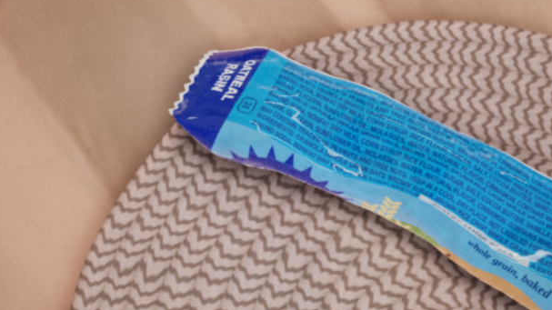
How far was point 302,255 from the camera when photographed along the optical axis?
0.238 m

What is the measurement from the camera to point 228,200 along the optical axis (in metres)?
0.240

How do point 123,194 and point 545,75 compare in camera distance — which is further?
point 545,75

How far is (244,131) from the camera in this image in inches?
8.94

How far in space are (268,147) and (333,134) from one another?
17mm

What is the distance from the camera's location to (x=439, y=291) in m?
0.238

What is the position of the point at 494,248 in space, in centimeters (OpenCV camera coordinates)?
(5.4, 2.3, 22.7)

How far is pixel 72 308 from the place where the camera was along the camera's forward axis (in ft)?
0.751

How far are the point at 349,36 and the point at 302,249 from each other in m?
0.062

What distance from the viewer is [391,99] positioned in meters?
0.230

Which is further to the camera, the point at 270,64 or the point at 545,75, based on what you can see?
the point at 545,75

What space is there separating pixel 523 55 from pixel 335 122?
68mm

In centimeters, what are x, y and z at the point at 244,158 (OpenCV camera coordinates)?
(-0.8, 0.1, 23.1)

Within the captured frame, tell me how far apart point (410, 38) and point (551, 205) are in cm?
6.4

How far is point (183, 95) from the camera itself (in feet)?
0.764

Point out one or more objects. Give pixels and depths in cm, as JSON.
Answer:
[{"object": "blue granola bar", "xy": [513, 203], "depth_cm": 22.6}]

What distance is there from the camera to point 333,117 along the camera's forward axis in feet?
0.753
